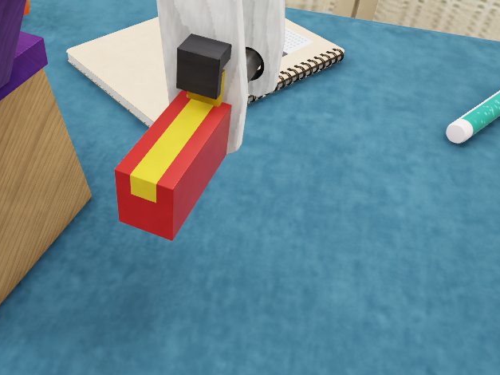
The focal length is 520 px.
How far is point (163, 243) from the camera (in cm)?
31.6
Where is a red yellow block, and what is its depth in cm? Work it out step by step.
Pixel: (190, 152)
Opposite edges: (130, 225), (224, 75)
Size in the image = √((224 − 130)² + (225 − 75)²) = 177 px
True size ≈ 4.8 cm
Distance = focal length × true size ÷ size in the image = 520 × 4.8 ÷ 177 = 14.1 cm
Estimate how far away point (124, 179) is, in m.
0.12
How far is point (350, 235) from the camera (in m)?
0.33
